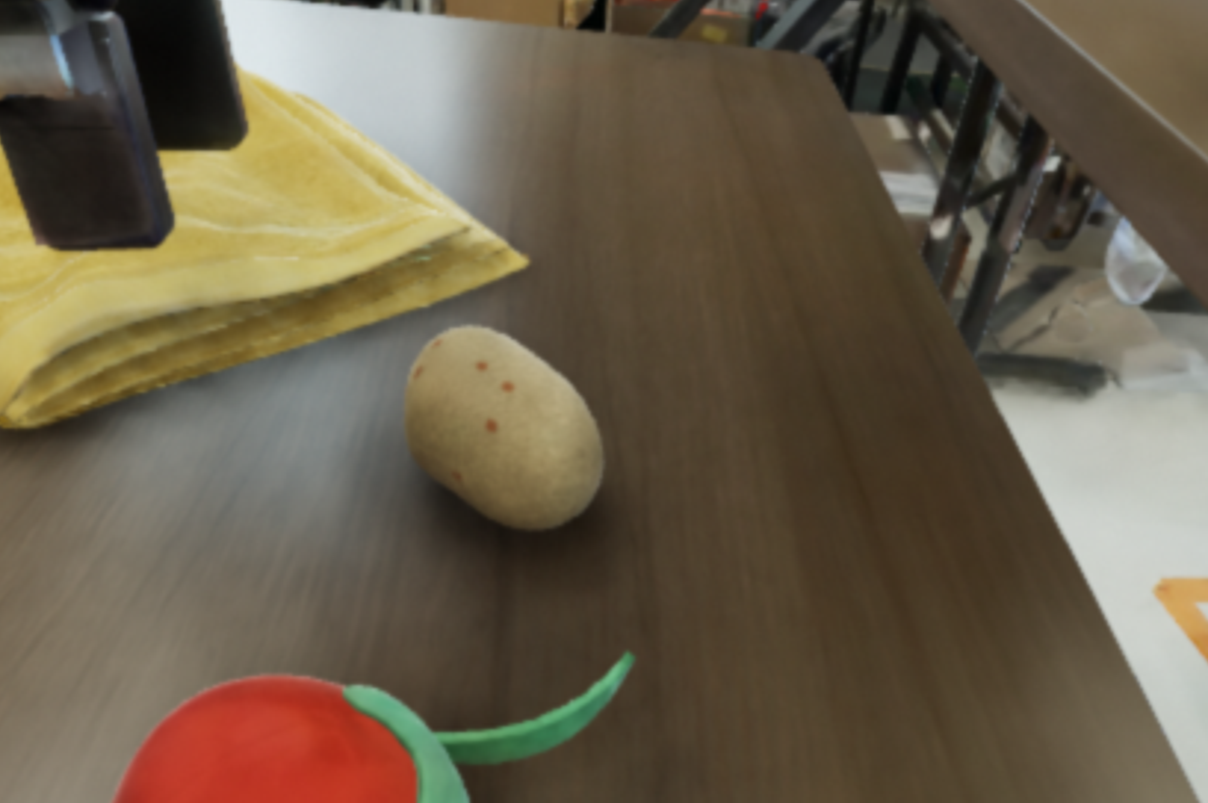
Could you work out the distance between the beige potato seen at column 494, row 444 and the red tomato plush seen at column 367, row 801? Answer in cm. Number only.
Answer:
10.7
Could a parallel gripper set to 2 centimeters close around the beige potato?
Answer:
No
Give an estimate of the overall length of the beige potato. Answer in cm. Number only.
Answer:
5.8
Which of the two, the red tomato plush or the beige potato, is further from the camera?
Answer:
beige potato
